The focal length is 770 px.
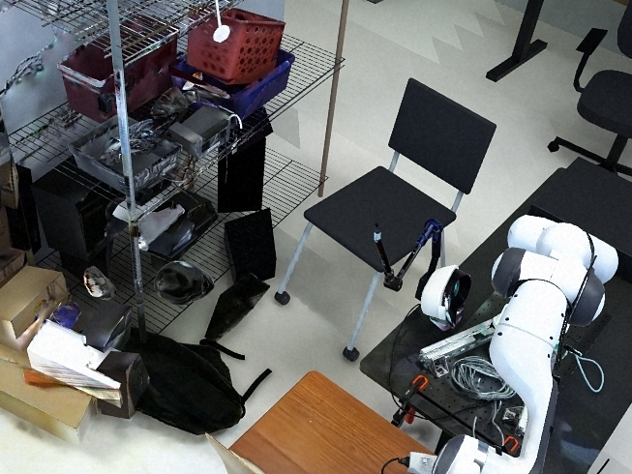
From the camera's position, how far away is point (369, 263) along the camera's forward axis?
2699mm

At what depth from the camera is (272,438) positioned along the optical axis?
70.81 inches

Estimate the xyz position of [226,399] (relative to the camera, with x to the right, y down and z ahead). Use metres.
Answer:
(-0.303, 0.556, 2.614)

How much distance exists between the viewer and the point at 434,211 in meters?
2.908

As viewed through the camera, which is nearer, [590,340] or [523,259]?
[523,259]

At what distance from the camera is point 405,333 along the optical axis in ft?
7.005

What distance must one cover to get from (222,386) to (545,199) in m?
1.245

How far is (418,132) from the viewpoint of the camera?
2931mm

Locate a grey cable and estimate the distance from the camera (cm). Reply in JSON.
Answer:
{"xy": [492, 395], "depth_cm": 196.5}

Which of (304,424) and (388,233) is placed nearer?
(304,424)

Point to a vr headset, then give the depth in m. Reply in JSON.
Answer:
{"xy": [440, 287], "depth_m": 2.049}

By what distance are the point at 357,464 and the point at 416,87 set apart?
1.566 meters

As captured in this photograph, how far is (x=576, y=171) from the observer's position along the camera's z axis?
2.593 metres

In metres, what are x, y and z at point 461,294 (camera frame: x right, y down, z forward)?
(0.406, 0.161, 2.168)

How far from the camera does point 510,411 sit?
6.422 feet

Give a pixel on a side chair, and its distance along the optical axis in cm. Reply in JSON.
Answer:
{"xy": [439, 141], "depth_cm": 288.0}

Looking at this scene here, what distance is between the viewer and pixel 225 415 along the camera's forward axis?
2.573m

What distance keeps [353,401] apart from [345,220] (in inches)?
40.84

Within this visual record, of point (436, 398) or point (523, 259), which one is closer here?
point (523, 259)

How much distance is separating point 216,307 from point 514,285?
1609 mm
